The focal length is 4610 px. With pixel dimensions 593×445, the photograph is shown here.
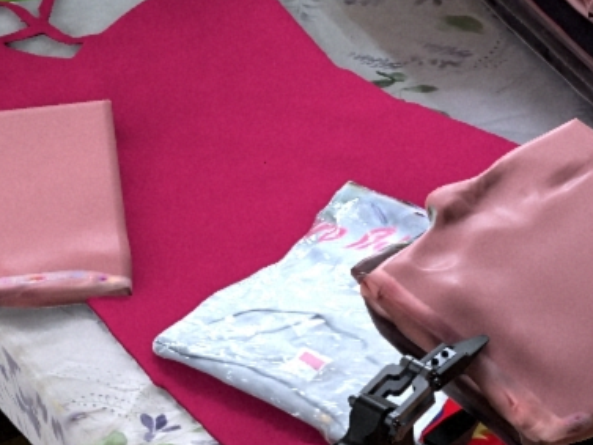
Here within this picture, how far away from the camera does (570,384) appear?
3049mm

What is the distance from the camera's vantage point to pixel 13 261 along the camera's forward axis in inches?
139.86

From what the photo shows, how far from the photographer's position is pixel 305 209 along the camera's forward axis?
3.612 metres

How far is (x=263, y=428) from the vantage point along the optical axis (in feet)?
11.211

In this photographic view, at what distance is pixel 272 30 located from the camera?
3.792m

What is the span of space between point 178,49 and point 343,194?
9.70 inches

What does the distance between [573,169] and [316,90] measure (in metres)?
0.544

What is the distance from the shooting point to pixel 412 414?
3.032m

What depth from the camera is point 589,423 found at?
9.931 feet

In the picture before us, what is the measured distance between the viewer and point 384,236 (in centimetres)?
355.9

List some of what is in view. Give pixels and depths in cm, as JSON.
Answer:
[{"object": "pink packet", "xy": [576, 343], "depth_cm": 307.7}]

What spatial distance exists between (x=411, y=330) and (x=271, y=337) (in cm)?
35.7

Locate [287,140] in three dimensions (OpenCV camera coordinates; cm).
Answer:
(-0.8, -6.5, 367.8)

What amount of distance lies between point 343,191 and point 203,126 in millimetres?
149

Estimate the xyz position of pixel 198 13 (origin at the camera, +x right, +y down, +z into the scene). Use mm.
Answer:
(-81, -173, 3814)

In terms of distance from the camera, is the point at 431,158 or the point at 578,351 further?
the point at 431,158
